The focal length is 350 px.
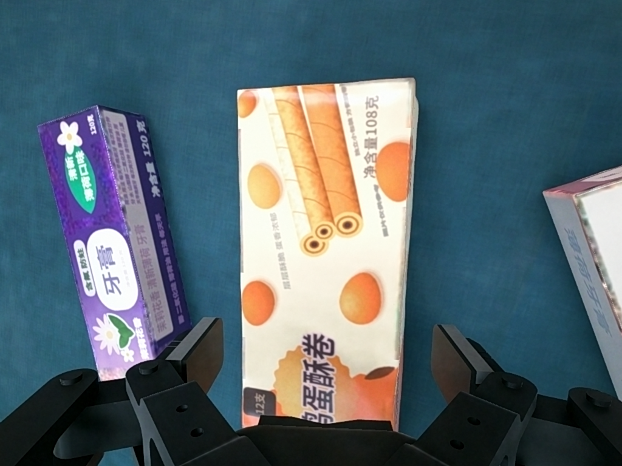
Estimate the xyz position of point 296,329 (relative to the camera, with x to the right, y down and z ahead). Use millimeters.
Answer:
(-8, 53, 192)

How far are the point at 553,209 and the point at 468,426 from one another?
0.16m

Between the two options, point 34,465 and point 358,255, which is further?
point 358,255

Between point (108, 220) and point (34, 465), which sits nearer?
point (34, 465)

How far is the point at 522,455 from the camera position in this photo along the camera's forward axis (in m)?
0.09

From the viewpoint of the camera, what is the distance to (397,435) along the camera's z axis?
0.252 ft

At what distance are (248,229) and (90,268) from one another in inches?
5.21

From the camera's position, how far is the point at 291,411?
20.1cm

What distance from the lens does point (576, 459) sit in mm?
87

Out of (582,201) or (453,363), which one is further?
(582,201)

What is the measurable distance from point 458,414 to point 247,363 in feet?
0.49

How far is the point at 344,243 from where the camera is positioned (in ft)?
0.58

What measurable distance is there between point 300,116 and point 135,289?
0.519 ft

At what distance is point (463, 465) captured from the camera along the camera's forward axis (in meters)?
0.06

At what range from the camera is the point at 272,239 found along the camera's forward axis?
0.19 m

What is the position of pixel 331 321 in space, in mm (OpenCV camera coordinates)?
(11, 46, 185)

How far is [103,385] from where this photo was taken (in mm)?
101

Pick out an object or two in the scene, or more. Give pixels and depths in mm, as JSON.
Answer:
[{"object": "wafer box", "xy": [300, 348], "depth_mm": 193}, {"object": "purple toothpaste box", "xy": [145, 272], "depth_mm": 239}]
